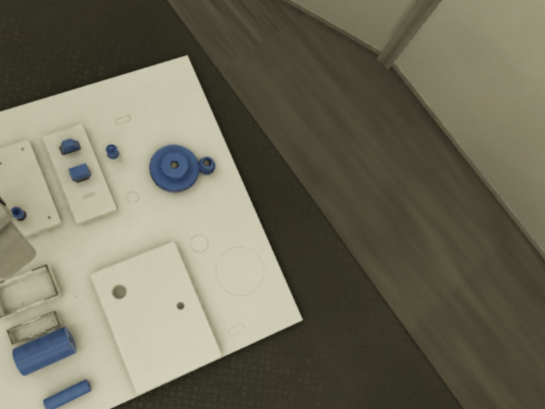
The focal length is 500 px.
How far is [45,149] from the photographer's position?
0.614m

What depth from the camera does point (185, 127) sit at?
2.150 feet

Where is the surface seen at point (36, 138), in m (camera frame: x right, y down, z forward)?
(-0.291, -0.080, 0.615)

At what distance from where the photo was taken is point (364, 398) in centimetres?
62.0

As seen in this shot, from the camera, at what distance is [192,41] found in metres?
0.693

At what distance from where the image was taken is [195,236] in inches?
24.51

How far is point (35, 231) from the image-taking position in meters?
0.579

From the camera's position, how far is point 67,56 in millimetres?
655

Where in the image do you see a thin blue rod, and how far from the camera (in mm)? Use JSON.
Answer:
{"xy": [63, 394], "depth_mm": 536}

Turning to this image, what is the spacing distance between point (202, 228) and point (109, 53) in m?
0.265

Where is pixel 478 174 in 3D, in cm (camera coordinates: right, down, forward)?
(63.7, -8.9, 155.9)

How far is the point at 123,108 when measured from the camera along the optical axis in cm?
64.5

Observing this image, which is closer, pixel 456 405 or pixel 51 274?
pixel 51 274

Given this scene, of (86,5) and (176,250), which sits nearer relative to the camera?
(176,250)

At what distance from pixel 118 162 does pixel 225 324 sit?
0.796 feet

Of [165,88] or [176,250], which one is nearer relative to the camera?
[176,250]

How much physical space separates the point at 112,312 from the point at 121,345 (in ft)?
0.130

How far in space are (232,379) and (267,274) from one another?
13.6 cm

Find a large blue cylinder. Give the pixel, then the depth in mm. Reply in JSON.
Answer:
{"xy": [26, 355], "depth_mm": 523}
